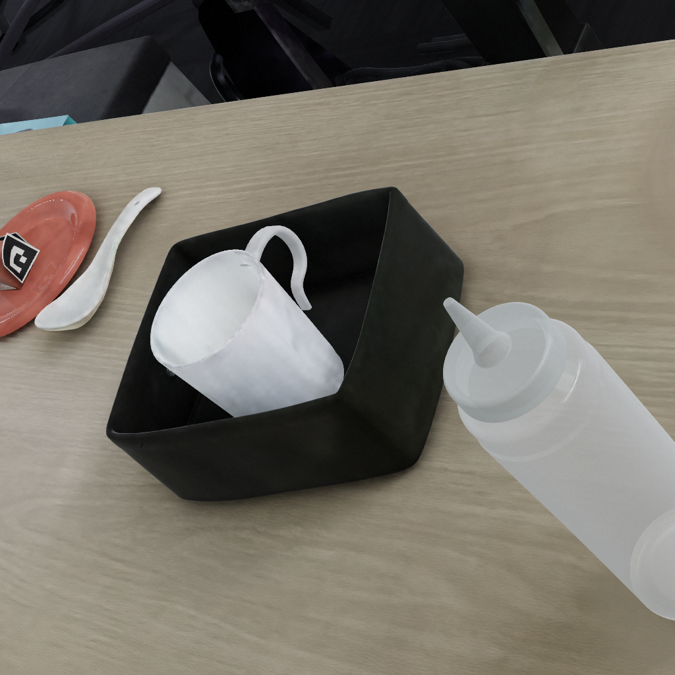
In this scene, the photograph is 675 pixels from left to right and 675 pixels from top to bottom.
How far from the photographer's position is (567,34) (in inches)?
48.54

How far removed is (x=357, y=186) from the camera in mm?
837

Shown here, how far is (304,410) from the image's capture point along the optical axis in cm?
64.3

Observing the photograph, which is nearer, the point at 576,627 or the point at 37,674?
the point at 576,627

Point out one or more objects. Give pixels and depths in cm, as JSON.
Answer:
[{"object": "white spoon", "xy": [76, 298], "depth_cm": 94.5}, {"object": "white mug", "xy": [217, 307], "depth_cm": 73.3}]

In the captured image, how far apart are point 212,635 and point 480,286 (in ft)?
0.748

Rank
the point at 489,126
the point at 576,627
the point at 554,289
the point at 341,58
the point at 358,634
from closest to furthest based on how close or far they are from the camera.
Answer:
the point at 576,627
the point at 358,634
the point at 554,289
the point at 489,126
the point at 341,58

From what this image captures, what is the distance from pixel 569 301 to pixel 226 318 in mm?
187

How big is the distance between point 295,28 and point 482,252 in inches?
28.10

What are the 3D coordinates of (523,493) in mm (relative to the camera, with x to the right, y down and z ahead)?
(85, 71, 622)

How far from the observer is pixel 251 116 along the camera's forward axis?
3.157ft

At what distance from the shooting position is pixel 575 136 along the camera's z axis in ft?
2.440

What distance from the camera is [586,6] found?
6.590ft

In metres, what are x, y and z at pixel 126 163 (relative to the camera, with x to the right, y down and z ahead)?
(-0.160, -0.132, 1.032)

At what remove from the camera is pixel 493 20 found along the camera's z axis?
1.201 m

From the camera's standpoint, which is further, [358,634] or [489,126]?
[489,126]

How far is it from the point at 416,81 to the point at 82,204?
29.0 centimetres

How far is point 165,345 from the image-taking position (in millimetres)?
709
